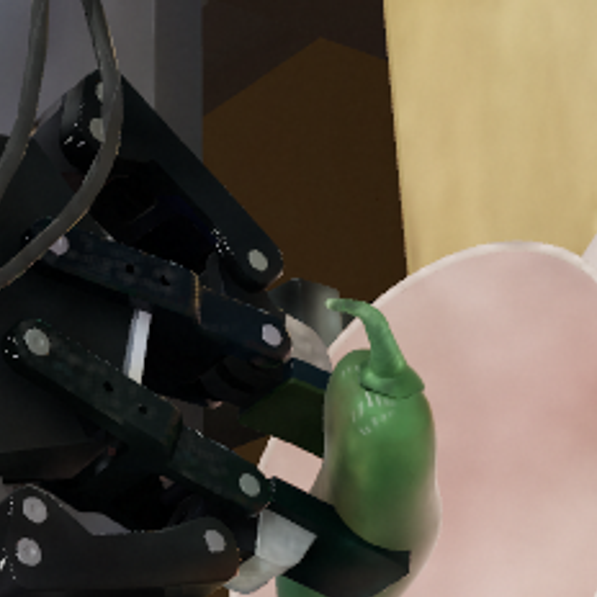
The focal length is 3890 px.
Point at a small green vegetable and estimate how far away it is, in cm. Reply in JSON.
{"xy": [382, 407], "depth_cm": 80.2}
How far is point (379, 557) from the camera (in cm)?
83.2
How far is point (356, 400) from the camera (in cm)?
80.5
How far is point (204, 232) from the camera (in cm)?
83.8
